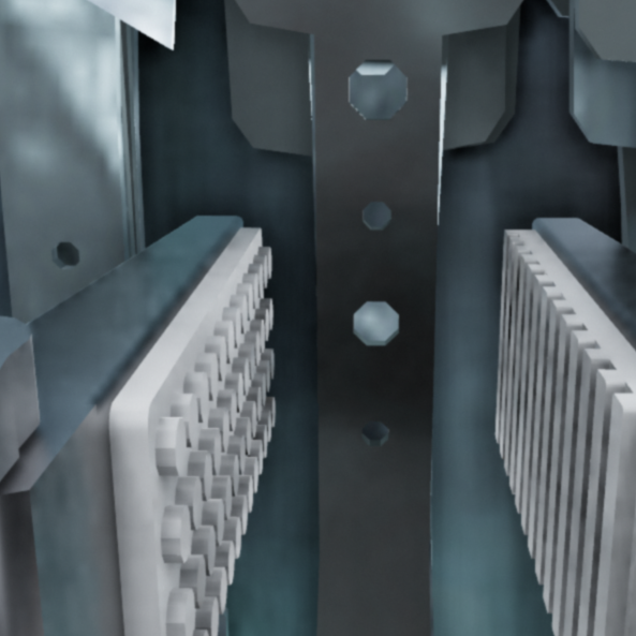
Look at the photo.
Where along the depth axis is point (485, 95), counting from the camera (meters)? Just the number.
0.106
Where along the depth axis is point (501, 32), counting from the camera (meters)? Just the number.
0.104
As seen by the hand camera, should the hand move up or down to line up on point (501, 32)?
up
